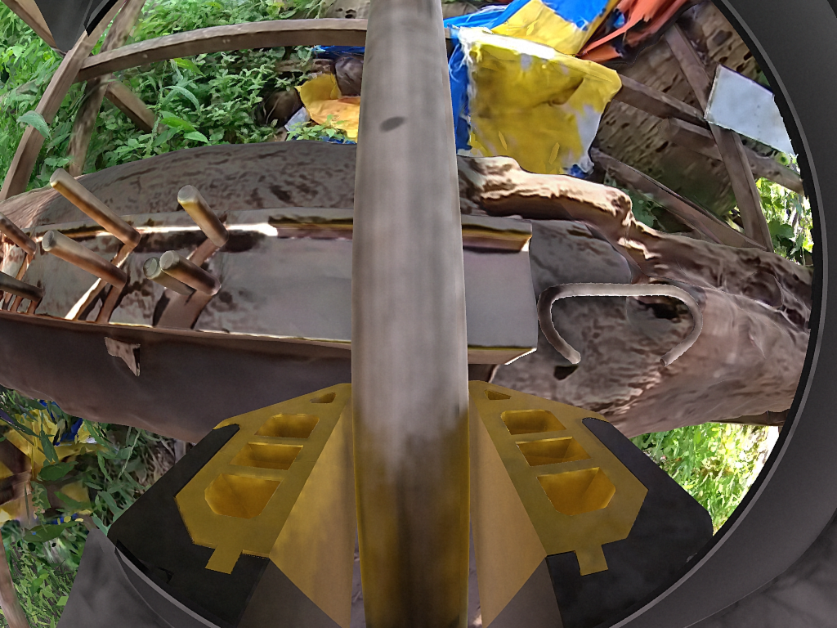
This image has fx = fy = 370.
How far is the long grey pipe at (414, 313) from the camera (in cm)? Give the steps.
Physical size ≈ 2.5 cm
Endpoints: (351, 314), (465, 313)
Size in pixels = √((465 - 351)² + (314 - 313)²) = 114 px
Depth = focal length · physical size / size in pixels = 370 · 2.5 / 114 = 8.1 cm
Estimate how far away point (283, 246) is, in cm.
15.3
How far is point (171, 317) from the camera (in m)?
0.140
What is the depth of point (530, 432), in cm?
7.7
